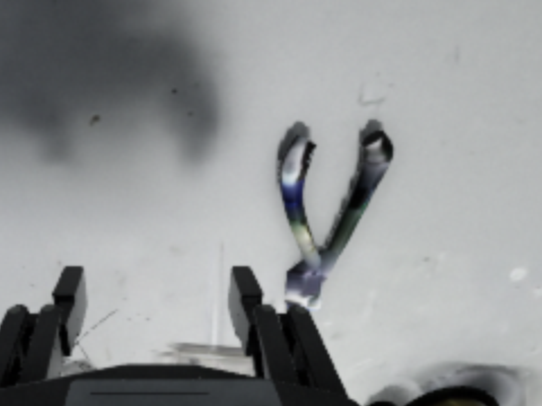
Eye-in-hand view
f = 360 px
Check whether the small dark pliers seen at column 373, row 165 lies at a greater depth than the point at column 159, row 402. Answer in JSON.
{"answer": true}

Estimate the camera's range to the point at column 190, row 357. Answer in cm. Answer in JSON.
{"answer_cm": 22.0}

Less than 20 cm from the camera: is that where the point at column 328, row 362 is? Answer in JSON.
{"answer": true}

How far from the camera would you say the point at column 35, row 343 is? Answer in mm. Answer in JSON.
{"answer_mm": 80}

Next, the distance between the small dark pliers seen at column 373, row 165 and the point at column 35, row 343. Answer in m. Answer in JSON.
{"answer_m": 0.172}

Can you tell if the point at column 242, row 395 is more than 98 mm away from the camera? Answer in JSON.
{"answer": false}

